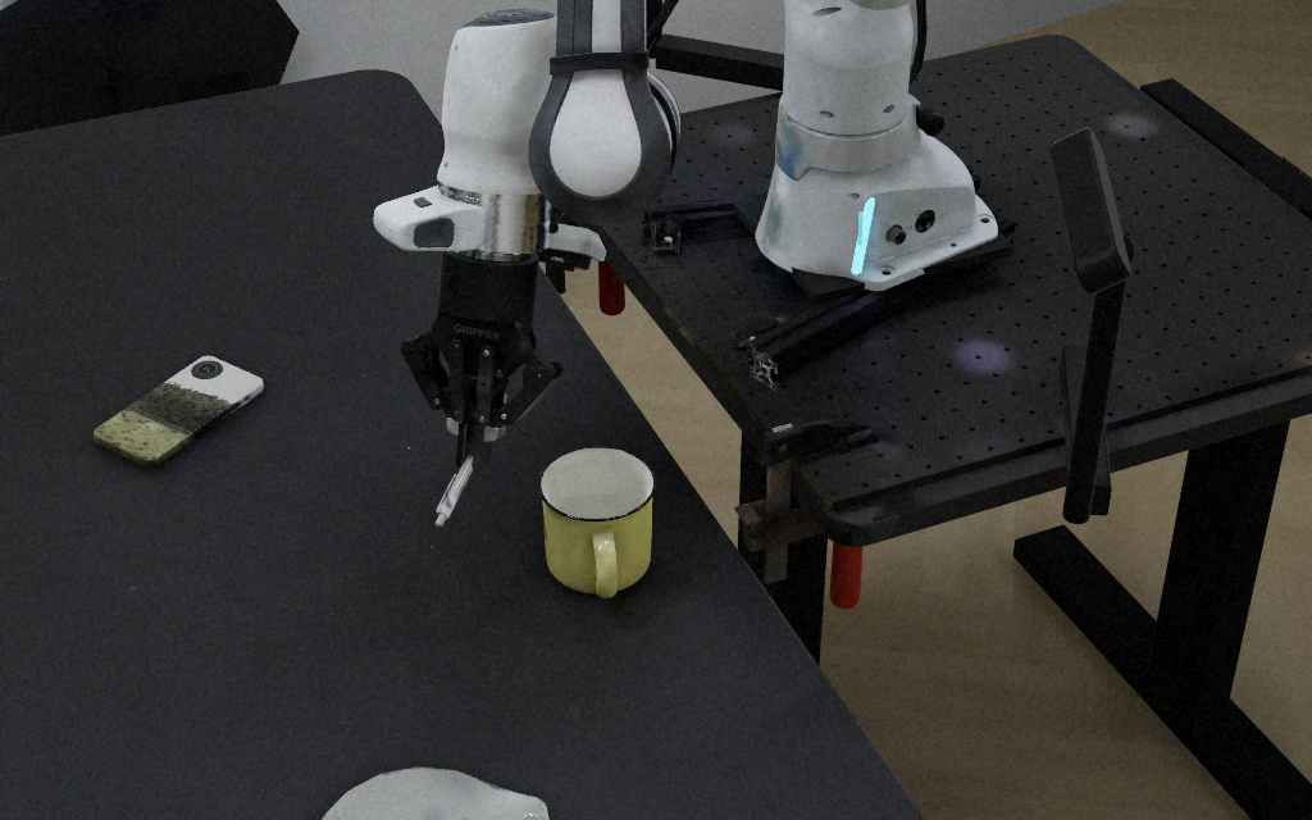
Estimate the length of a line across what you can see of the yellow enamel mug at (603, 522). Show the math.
Physical size ≈ 8.8 cm
Endpoints: (543, 522), (652, 522)
Size in pixels = 652 - 543 = 109 px
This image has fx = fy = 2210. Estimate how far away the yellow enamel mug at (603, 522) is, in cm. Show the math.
Depth = focal length * physical size / size in pixels = 2210 * 8.8 / 109 = 178.4 cm
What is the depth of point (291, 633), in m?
1.76
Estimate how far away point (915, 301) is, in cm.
202.5
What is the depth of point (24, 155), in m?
2.36
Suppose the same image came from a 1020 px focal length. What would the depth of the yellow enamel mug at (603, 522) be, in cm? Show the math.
Depth = focal length * physical size / size in pixels = 1020 * 8.8 / 109 = 82.3 cm
